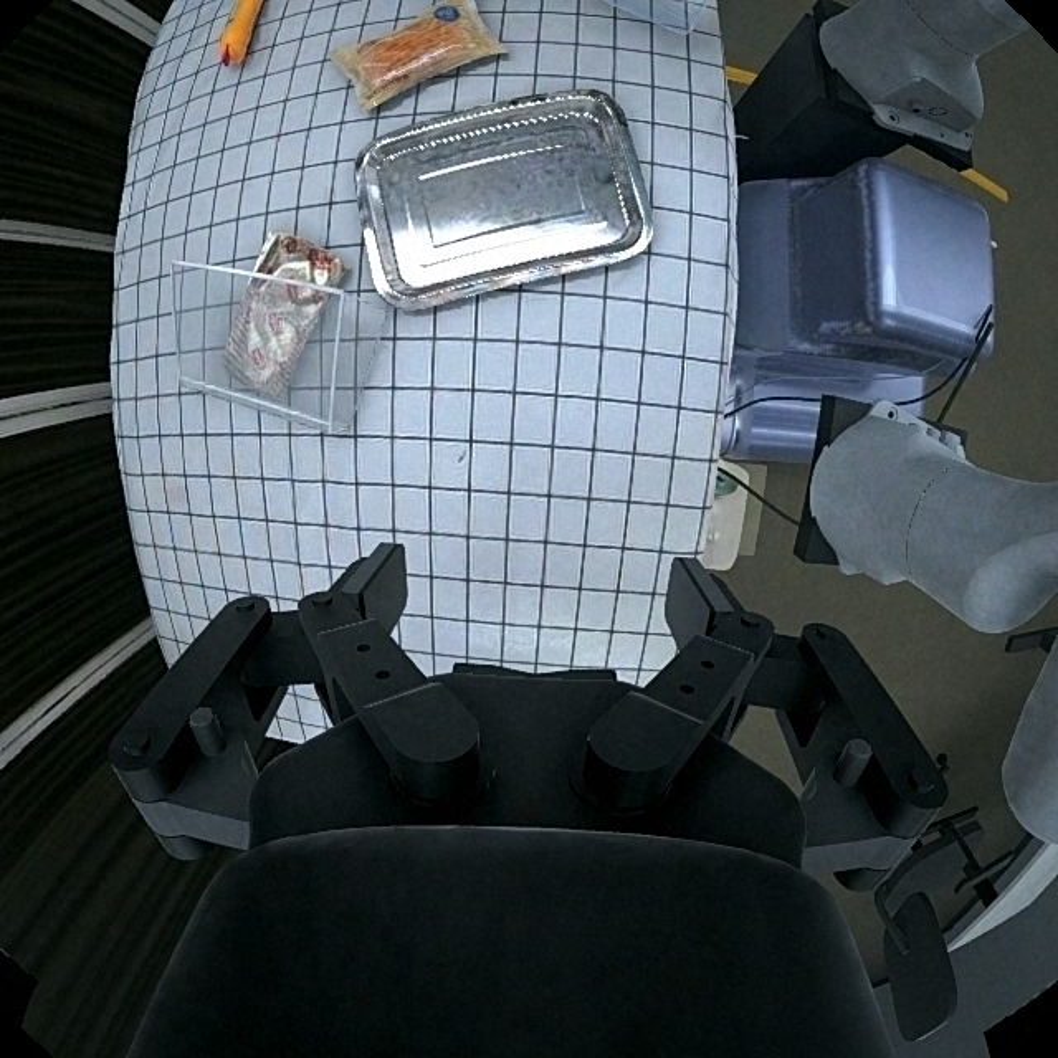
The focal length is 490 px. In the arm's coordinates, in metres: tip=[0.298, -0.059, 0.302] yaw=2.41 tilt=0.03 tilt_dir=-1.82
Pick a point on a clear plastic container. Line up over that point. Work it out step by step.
Clear plastic container: pixel (309, 352)
Spot straight below the gripper: (546, 439)
Offset right in the picture ~ -0.200 m
Offset up in the picture ~ 0.080 m
Picture right, in the arm's axes = (cos(yaw), sin(yaw)) = (cos(2.41), sin(2.41)) = (-0.744, 0.668)
Picture up, in the arm's axes = (-sin(yaw), cos(yaw)) = (-0.668, -0.744)
Move = offset right * picture right + offset up * picture up = -0.200 * (-0.744, 0.668) + 0.080 * (-0.668, -0.744) = (0.095, -0.193) m
Goal = tip + move = (0.298, -0.059) + (0.095, -0.193) = (0.393, -0.252) m
Distance to move = sqrt(0.095**2 + (-0.193)**2) = 0.215 m
Lined up already (within 0.02 m)? 0.215 >= 0.02, so no
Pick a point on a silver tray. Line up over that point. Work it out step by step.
Silver tray: pixel (518, 209)
Spot straight below the gripper: (546, 439)
Offset right in the picture ~ -0.034 m
Offset up in the picture ~ 0.216 m
Picture right, in the arm's axes = (cos(yaw), sin(yaw)) = (cos(2.41), sin(2.41)) = (-0.744, 0.668)
Picture up, in the arm's axes = (-sin(yaw), cos(yaw)) = (-0.668, -0.744)
Move = offset right * picture right + offset up * picture up = -0.034 * (-0.744, 0.668) + 0.216 * (-0.668, -0.744) = (-0.119, -0.183) m
Goal = tip + move = (0.298, -0.059) + (-0.119, -0.183) = (0.179, -0.242) m
Distance to move = sqrt((-0.119)**2 + (-0.183)**2) = 0.218 m
Lined up already (within 0.02 m)? 0.218 >= 0.02, so no
